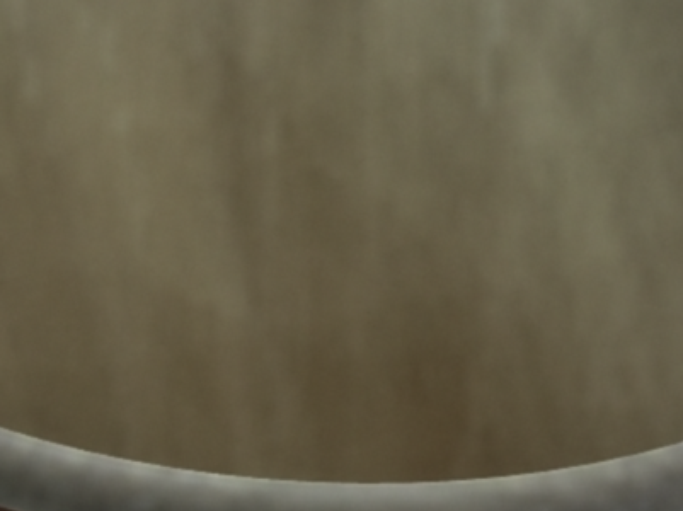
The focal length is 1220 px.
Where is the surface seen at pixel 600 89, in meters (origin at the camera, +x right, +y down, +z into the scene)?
(0.026, -0.017, 0.122)

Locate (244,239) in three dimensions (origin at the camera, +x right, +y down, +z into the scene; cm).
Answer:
(-1.1, -0.2, 14.0)

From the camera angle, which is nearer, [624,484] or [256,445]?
[624,484]

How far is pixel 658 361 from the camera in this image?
0.126 metres

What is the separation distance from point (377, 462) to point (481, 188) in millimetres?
43

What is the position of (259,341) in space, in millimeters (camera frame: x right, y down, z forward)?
(-10, 10, 148)

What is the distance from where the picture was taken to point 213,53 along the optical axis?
12.9cm

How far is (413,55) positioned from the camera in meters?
0.130

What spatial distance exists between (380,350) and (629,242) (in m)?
0.036

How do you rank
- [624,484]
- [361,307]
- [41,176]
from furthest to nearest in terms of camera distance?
1. [361,307]
2. [41,176]
3. [624,484]

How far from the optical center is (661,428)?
0.127 m

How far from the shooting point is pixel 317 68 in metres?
0.131

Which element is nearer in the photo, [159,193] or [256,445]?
[159,193]

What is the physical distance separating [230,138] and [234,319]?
23 millimetres

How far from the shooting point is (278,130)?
0.441ft

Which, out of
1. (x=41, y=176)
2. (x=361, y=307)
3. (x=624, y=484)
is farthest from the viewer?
(x=361, y=307)

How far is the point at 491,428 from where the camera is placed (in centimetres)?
14.8

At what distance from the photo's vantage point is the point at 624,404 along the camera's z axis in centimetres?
13.2

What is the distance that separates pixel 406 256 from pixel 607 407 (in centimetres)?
2.8

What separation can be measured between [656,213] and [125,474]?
8.2 cm

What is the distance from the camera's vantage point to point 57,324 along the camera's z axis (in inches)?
5.12

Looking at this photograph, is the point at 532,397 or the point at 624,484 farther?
the point at 532,397

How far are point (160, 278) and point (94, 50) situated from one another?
28mm
